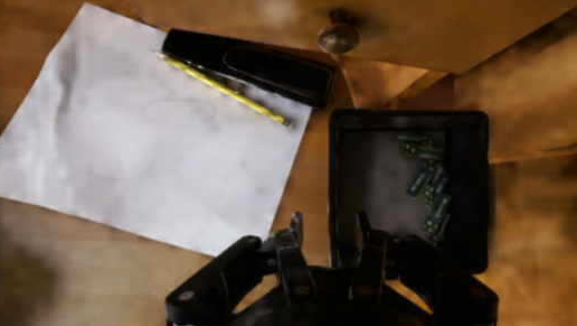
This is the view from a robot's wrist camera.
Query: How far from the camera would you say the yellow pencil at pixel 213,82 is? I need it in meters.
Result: Around 0.305 meters.
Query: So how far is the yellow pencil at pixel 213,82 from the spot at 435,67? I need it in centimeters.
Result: Around 23.7 centimeters.
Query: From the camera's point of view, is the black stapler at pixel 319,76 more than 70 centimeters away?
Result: Nope.
